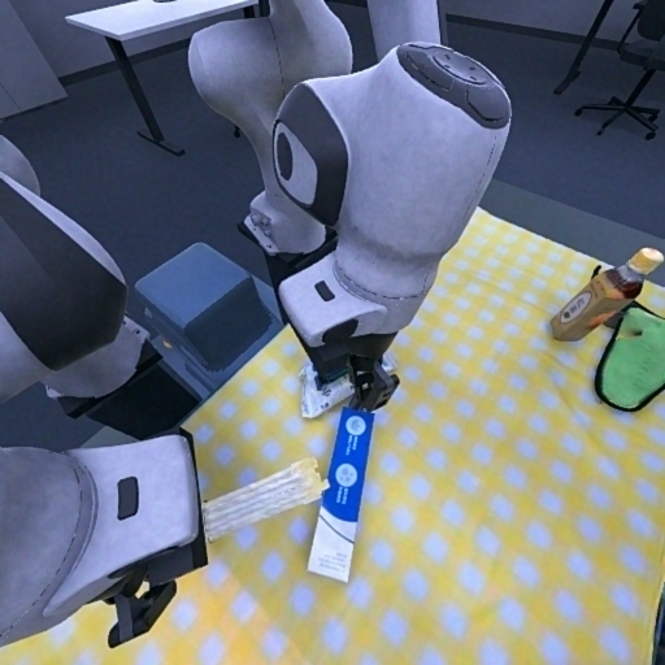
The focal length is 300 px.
Is the point at x=535, y=260 nearer the camera than the point at x=465, y=387, or is it the reverse?
the point at x=465, y=387
How far is the drink bottle at x=569, y=322 from me, looking through this camera?
about 555mm
Of the two, the point at x=108, y=368 and the point at x=291, y=12, which is closest to the camera?
the point at x=291, y=12
What distance separates the point at x=260, y=140 from the camera?
about 524mm
Roughly how far is the point at x=535, y=260 from the drink bottle at x=569, y=322 in the actual scene?
about 230mm
distance the point at x=465, y=387 and the point at x=648, y=590
about 329mm
